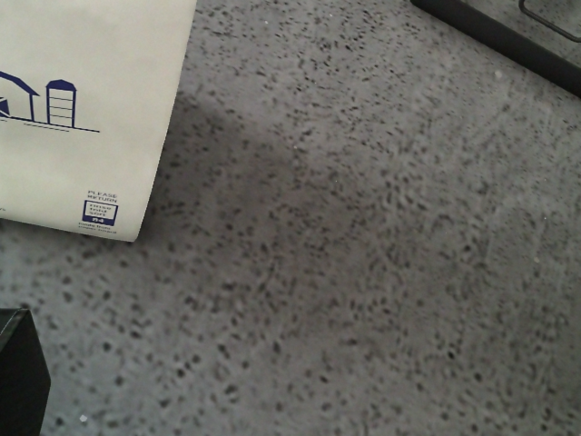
1. Looking at this photo, what's the depth of the cup rack at pixel x=495, y=34?
12.7 in
2. Please estimate how far the spot at pixel x=218, y=391 lies from the cup rack at pixel x=495, y=34.
9.1 in
3. camera to the spot at pixel x=422, y=39 distance pls
12.4 in
4. The spot at pixel x=467, y=402 and the spot at pixel x=166, y=265: distance?
4.6 in
